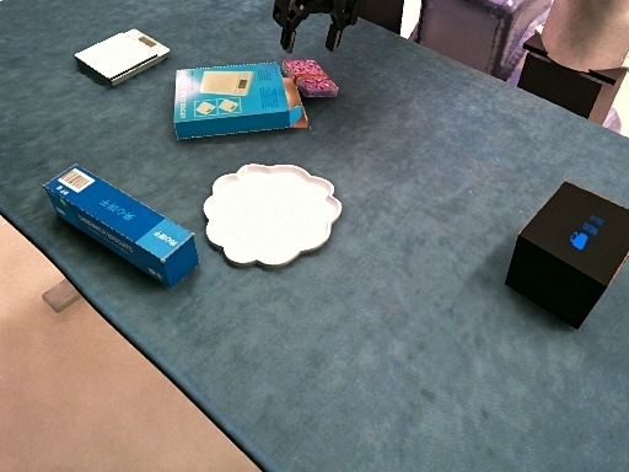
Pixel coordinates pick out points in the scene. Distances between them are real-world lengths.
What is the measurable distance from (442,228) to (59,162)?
55.1 cm

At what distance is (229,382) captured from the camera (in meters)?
0.636

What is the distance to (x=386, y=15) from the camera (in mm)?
1319

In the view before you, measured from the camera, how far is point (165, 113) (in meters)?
0.939

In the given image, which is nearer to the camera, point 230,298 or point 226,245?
point 230,298

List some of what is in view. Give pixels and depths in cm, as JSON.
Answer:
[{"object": "blue kitchen scale box", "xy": [229, 91], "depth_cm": 92.4}, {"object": "black box", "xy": [580, 240], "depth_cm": 65.3}]

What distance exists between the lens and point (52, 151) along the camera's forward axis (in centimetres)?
88.0

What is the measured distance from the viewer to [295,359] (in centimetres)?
65.5

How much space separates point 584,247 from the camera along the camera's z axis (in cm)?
64.6

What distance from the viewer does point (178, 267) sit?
2.327 ft

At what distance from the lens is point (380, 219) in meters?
0.791

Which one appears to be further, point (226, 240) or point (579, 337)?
point (226, 240)

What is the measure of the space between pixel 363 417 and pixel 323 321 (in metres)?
0.122

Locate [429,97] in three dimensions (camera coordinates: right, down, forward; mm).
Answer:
(186, -223, 967)

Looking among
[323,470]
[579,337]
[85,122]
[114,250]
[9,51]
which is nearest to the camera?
[323,470]

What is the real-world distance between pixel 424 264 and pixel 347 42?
51.5 centimetres

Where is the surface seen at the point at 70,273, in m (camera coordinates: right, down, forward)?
(-0.298, 0.046, 0.731)

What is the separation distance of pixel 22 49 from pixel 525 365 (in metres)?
0.972
